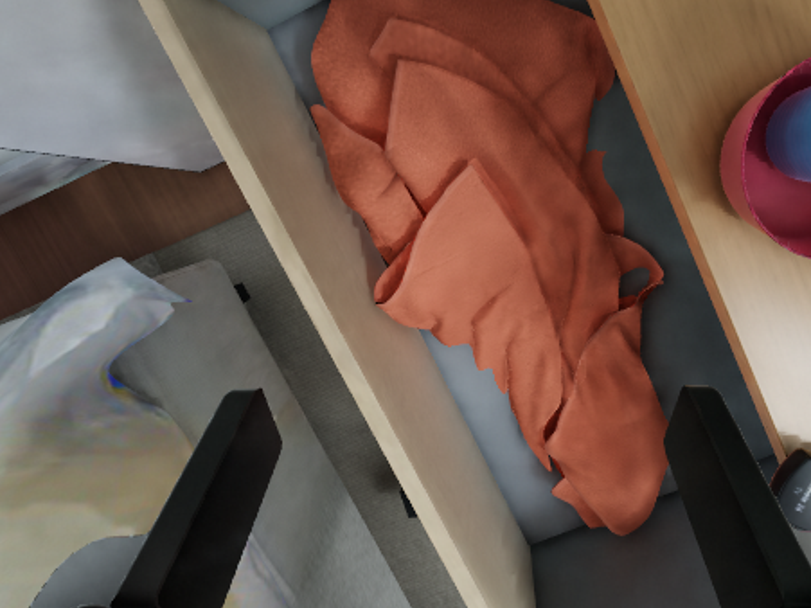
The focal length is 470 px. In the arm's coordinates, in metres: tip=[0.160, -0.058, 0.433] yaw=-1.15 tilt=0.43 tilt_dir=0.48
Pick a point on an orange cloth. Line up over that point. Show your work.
Orange cloth: pixel (448, 178)
Spot straight below the gripper: (485, 213)
Gap right in the image ≈ -0.038 m
Gap up in the image ≈ 0.036 m
Image right, in the arm's axes = (cos(yaw), sin(yaw)) = (cos(-1.15), sin(-1.15)) = (0.408, -0.913)
Image up, in the arm's axes = (-sin(yaw), cos(yaw)) = (0.913, 0.408)
Move = gap right * image right + gap up * image up = -0.038 * (0.408, -0.913) + 0.036 * (0.913, 0.408) = (0.017, 0.049) m
New position = tip + move = (0.160, -0.058) + (0.017, 0.049) = (0.177, -0.009) m
Length of the move = sqrt(0.017^2 + 0.049^2) = 0.052 m
Lined up before moving (within 0.02 m)? 0.052 >= 0.02, so no
